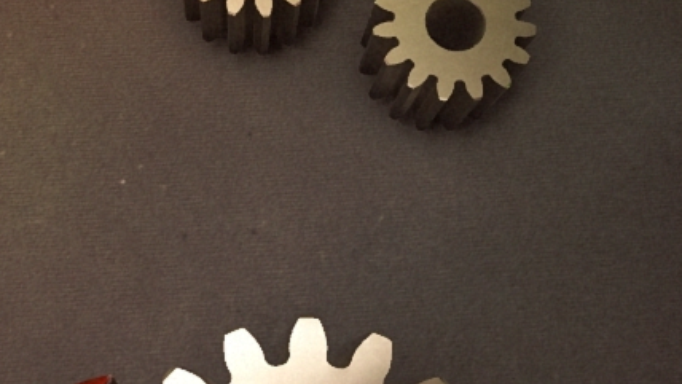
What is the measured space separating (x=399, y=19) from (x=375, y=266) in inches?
2.57

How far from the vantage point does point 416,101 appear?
0.722ft

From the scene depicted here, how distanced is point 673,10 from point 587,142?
5.0cm

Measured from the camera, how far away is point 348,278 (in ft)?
0.698

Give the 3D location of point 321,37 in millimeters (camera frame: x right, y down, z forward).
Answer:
(-6, -45, 228)

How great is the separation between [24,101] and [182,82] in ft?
0.147

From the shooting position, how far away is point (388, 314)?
212 millimetres

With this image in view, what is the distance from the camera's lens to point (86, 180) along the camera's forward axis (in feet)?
0.688

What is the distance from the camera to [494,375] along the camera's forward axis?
0.694 ft

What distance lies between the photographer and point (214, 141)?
0.712 ft

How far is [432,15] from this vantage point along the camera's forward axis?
21.6cm

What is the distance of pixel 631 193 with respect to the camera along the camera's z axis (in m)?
0.229

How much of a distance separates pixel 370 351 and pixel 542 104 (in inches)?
6.25

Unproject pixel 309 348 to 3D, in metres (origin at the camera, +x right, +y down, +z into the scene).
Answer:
(-0.004, 0.018, 0.088)

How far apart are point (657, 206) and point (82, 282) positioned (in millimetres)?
160

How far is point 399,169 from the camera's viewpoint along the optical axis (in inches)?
8.73

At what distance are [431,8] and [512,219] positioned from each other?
0.202 ft

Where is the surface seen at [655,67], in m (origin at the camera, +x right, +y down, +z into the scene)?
(0.090, -0.036, 0.239)
